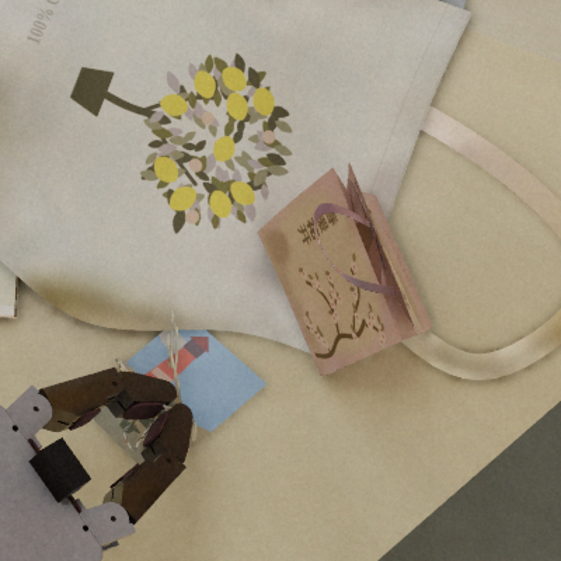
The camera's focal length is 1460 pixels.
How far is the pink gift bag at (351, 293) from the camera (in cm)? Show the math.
Actual size ≈ 14.9 cm
Endpoints: (306, 189), (377, 351)
Size in the image = √((377 − 306)² + (351 − 189)²) = 177 px
Distance = focal length × actual size ÷ size in the image = 1460 × 14.9 ÷ 177 = 122.9 cm
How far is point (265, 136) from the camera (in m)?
1.38
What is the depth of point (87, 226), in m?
1.35
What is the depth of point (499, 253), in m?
1.38
